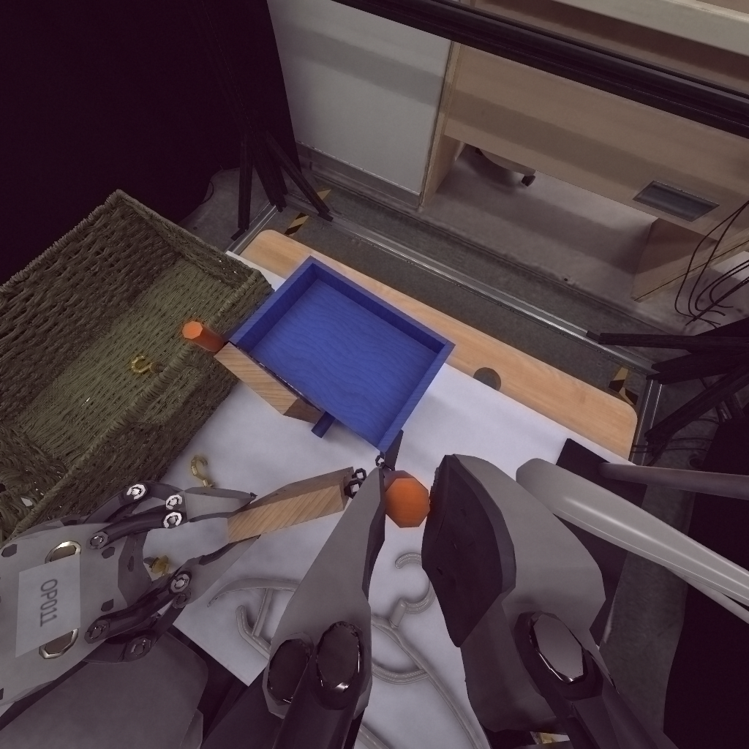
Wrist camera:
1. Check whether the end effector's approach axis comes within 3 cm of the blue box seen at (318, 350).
No.
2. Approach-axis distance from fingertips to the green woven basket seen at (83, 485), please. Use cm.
9.1
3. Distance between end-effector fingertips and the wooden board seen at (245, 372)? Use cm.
16.8
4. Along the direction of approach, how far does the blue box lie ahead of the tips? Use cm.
15.0
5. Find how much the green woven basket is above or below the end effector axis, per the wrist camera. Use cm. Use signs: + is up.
-14.7
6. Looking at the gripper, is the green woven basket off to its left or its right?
left
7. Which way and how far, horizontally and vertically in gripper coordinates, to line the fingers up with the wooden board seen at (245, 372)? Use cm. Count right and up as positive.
[-12.3, -2.0]
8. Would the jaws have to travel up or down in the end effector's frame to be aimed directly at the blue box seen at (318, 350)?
down
